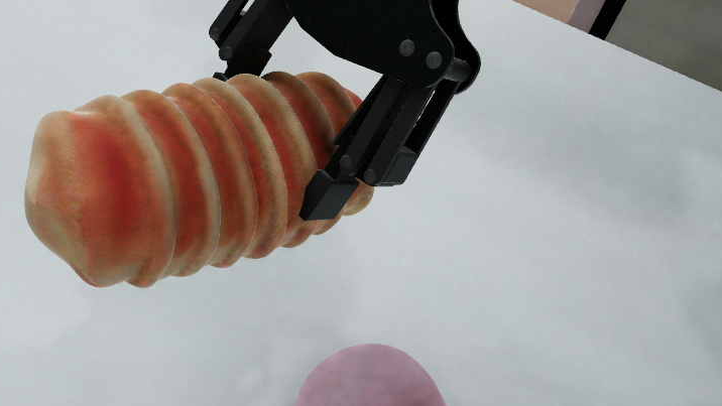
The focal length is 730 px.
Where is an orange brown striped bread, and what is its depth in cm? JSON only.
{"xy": [259, 137], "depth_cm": 23.9}
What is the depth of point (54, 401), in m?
0.306
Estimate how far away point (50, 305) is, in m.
0.337
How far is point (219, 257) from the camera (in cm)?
23.5
